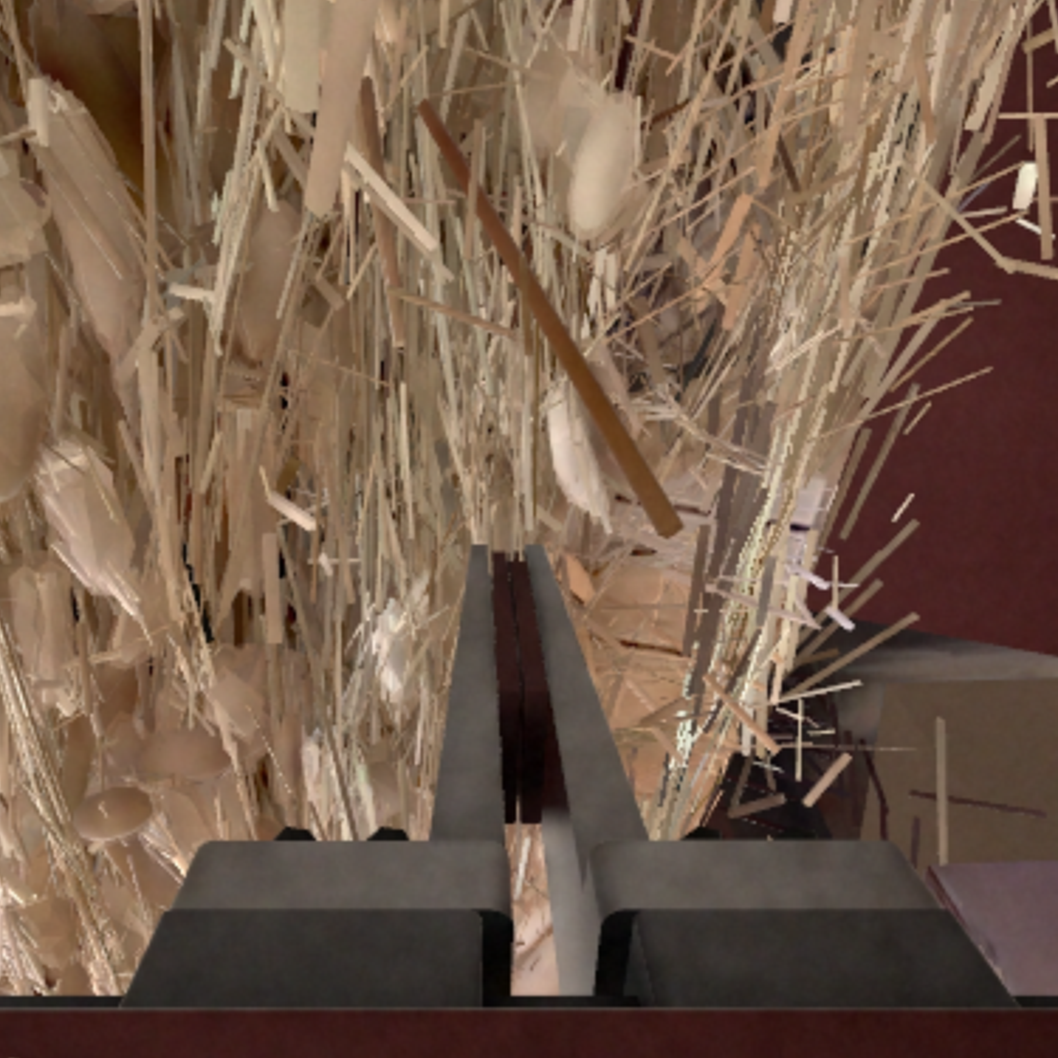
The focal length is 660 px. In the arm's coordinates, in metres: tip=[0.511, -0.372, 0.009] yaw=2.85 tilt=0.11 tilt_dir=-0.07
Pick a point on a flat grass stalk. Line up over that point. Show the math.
Flat grass stalk: at (227, 588)
Going straight down, the gripper lands at: (515, 532)
Gap right in the image: about -0.062 m
Gap up in the image: about -0.006 m
Image right, in the arm's axes = (cos(yaw), sin(yaw)) = (cos(2.85), sin(2.85)) = (-0.958, 0.287)
Image up, in the arm's axes = (-sin(yaw), cos(yaw)) = (-0.287, -0.958)
Move = gap right * image right + gap up * image up = -0.062 * (-0.958, 0.287) + (-0.006) * (-0.287, -0.958) = (0.061, -0.012) m
Target = tip + move = (0.511, -0.372) + (0.061, -0.012) = (0.572, -0.384) m
Distance to move = sqrt(0.061^2 + (-0.012)^2) = 0.062 m
Lined up before moving (within 0.02 m)? 0.062 >= 0.02, so no
